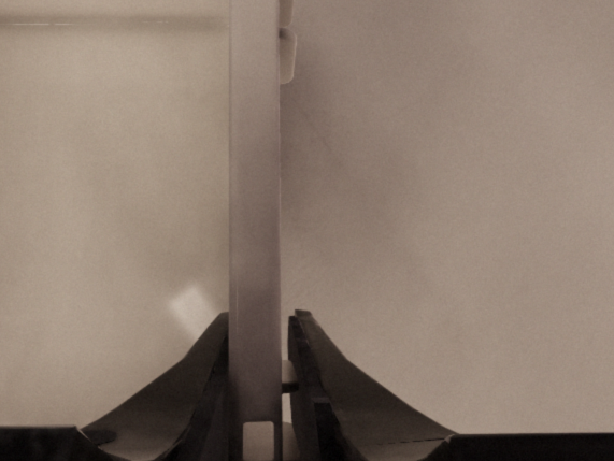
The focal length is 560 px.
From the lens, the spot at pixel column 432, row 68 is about 37.1 cm away.
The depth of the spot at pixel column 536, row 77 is 37.4 cm.
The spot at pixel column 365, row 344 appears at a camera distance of 36.7 cm.
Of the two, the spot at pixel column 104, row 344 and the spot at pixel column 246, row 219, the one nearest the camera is the spot at pixel column 246, row 219.
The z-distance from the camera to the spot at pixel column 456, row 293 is 37.0 cm.
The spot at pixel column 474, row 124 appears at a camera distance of 37.2 cm.
